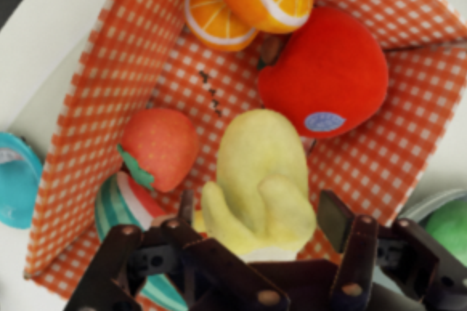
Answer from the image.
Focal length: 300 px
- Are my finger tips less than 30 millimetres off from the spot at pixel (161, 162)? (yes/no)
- no
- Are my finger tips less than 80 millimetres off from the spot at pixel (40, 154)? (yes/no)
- no
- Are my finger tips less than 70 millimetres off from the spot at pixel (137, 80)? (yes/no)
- no
